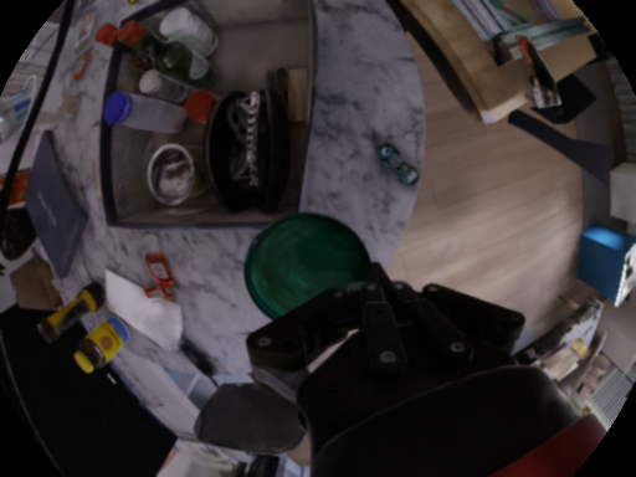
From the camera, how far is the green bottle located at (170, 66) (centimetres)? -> 19.5
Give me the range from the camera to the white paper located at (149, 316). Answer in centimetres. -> 40.8
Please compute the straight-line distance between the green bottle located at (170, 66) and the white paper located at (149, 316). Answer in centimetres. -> 46.7
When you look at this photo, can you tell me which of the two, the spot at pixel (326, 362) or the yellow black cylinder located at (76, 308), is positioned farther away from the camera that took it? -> yellow black cylinder located at (76, 308)
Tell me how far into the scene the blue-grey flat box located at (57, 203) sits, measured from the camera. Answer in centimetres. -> 32.6
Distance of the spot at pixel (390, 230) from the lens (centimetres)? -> 34.4
